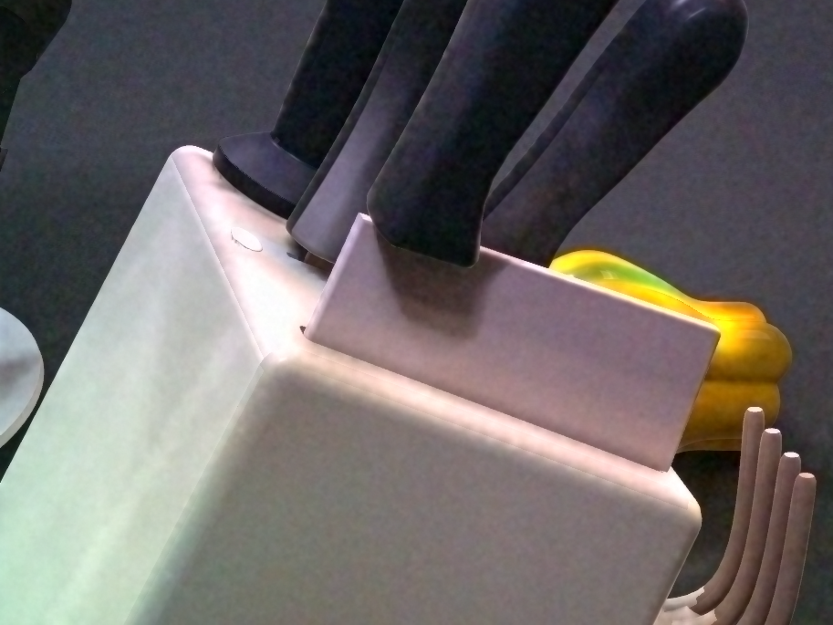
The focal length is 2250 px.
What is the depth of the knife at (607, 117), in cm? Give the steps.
Physical span ~ 1.4 cm
Opposite edges: (574, 89), (648, 152)
Span in pixels = sqrt((648 - 574)**2 + (152 - 89)**2) = 97 px
Depth = focal length * physical span / span in pixels = 2250 * 1.4 / 97 = 32.5 cm
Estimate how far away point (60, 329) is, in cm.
56.4
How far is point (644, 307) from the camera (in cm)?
28.2
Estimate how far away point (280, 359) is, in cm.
26.1
